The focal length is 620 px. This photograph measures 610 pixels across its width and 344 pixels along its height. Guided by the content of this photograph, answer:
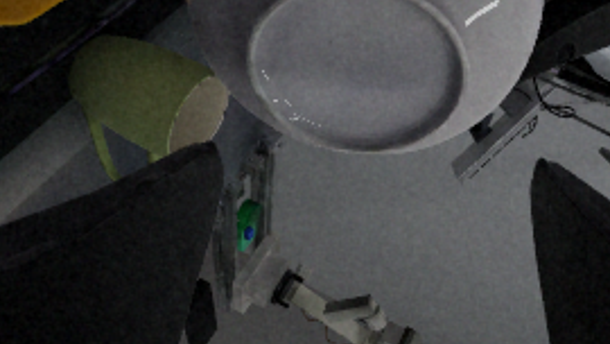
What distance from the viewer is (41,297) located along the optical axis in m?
0.088

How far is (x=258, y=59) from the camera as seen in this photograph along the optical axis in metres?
0.165

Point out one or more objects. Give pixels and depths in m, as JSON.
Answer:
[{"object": "white bowl", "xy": [346, 3], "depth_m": 0.149}, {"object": "light green mug", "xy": [175, 112], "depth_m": 0.492}]

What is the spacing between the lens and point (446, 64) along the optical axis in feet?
0.516

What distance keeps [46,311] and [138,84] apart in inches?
16.93

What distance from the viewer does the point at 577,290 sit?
0.106 m

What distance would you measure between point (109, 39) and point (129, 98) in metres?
0.062

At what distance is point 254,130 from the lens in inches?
38.98

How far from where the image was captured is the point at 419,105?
17.0 centimetres

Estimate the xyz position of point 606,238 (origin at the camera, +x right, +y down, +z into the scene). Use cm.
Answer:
(4.8, 1.1, 9.1)

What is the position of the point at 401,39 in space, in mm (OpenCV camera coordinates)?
(25, -34, 155)

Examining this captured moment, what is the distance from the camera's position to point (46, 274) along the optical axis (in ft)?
0.289

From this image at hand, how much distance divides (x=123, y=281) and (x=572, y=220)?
78 mm

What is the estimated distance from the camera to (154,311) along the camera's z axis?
0.406ft

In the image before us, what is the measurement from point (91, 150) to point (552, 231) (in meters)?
0.551
